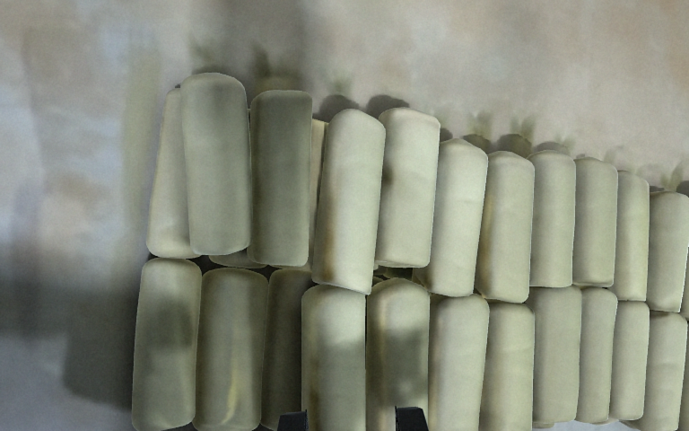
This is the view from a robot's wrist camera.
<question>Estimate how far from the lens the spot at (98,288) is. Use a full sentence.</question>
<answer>The distance from the camera to the spot at (98,288) is 8.1 in.</answer>
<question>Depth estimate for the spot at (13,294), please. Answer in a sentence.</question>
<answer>The distance between the camera and the spot at (13,294) comes out to 7.6 in.</answer>
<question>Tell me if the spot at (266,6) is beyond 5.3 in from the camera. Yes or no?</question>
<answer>Yes.</answer>
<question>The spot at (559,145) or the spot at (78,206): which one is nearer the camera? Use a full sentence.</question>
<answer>Between the spot at (559,145) and the spot at (78,206), the one closer to the camera is the spot at (78,206).</answer>
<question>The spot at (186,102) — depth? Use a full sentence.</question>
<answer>The photo places the spot at (186,102) at a depth of 7.1 in.</answer>
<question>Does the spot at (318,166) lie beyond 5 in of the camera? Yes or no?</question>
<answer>Yes.</answer>
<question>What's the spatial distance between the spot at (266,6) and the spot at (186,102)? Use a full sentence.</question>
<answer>Going straight from the spot at (266,6) to the spot at (186,102) covers 3.4 in.</answer>
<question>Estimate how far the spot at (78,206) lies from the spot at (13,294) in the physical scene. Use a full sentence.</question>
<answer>The 3D distance between the spot at (13,294) and the spot at (78,206) comes to 1.5 in.</answer>
